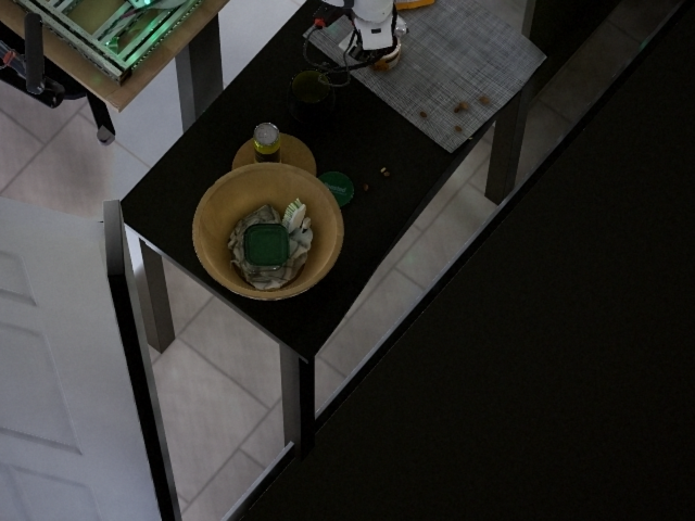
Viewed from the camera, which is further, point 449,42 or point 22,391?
point 449,42

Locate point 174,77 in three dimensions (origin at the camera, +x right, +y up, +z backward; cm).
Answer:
(-45.1, 47.6, -561.5)

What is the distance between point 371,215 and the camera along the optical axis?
464.0 centimetres

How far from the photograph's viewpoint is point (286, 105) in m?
4.75

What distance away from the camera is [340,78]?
4775mm

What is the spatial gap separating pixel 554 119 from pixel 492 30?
0.80 metres

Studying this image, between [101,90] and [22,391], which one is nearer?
[22,391]

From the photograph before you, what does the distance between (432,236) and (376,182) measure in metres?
0.79

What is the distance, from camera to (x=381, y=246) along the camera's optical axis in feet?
15.13

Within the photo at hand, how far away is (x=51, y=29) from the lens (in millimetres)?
4813

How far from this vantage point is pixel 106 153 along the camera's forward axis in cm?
552.3

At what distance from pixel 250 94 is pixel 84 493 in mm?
968

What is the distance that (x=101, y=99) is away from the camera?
4780mm

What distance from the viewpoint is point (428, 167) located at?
4688 mm

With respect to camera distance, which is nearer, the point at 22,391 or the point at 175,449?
the point at 22,391

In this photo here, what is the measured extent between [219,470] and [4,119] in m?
1.11

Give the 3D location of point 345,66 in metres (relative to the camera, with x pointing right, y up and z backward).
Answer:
(-0.003, 0.415, -4.622)
